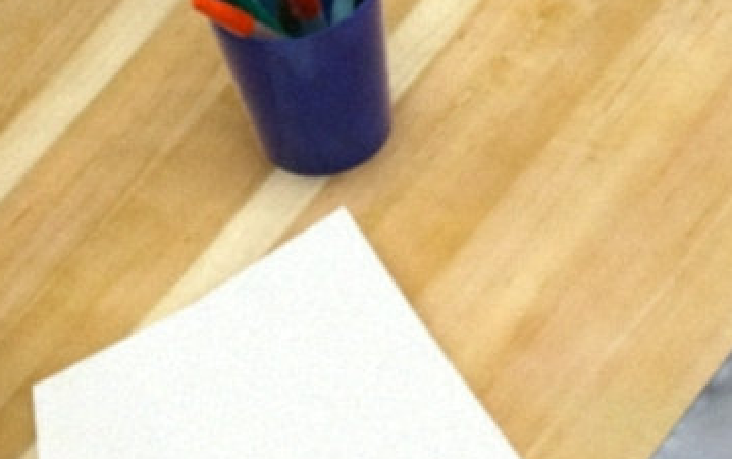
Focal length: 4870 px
What's the distance to point x=494, y=321 from the camera position? Give it in m. Format: JSON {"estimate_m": 2.11}
How far does the camera sit from point x=612, y=256? Give it in m. Format: JSON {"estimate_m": 2.12}
Estimate the camera's range to point x=659, y=223. Give it in m. Format: JSON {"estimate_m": 2.13}
Q: distance between point x=153, y=227 and point x=659, y=223? Give it in m. Format: JSON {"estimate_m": 0.23}
Distance of point x=386, y=168 relative to point x=722, y=103? Give it in m. Format: JSON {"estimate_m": 0.15}
Point x=386, y=168 — depth? Give it in m. Format: JSON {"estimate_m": 2.18}
Give me the depth of point x=722, y=103. Give it in m. Format: JSON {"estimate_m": 2.17}
How far apart are point x=237, y=217 and point x=494, y=321 in real space, point to point? Give it in m. Format: JSON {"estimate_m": 0.14}
